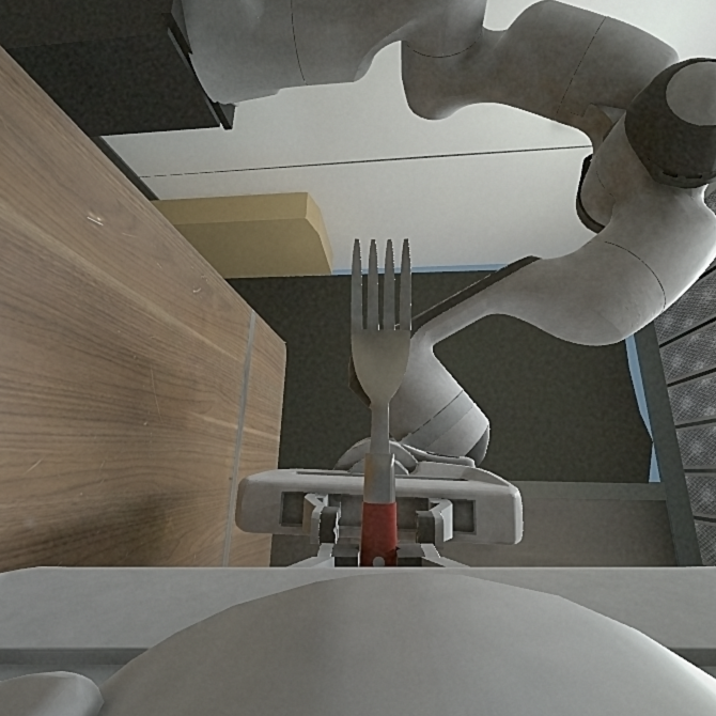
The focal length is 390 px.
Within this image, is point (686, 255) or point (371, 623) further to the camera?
point (686, 255)

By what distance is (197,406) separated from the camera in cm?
53.6

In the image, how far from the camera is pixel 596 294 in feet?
1.265

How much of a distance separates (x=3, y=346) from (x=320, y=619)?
1.165ft

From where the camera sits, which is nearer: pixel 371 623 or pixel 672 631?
pixel 371 623

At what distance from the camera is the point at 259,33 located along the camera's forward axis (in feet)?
1.652

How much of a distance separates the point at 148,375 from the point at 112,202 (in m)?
0.178

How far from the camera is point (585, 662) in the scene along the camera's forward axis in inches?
0.94

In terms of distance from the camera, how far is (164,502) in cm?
46.2

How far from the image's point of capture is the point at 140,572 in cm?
9.8

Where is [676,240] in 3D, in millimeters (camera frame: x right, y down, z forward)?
(316, -116, 377)

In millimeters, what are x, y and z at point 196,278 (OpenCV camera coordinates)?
(-220, -108, 536)

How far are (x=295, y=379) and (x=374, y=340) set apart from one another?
1.974 meters

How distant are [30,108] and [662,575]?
456 millimetres

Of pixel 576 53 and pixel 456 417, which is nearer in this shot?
pixel 456 417

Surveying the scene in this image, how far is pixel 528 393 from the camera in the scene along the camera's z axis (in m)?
1.936

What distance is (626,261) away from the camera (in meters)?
0.382
